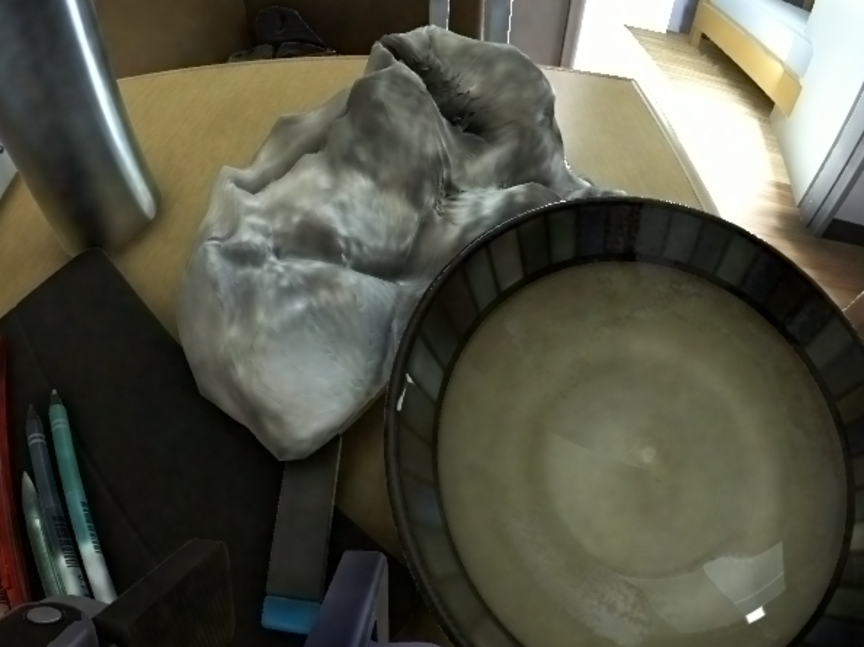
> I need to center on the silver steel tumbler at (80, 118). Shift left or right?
left
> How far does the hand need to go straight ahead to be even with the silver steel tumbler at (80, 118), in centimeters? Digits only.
9.3
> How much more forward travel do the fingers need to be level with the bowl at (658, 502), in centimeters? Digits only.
8.2
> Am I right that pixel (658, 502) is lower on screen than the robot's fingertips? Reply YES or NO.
NO
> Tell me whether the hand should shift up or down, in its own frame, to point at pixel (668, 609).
down
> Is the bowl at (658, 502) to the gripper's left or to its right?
right
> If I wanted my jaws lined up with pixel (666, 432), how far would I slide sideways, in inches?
right: 5.1
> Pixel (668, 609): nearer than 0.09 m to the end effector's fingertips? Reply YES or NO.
NO
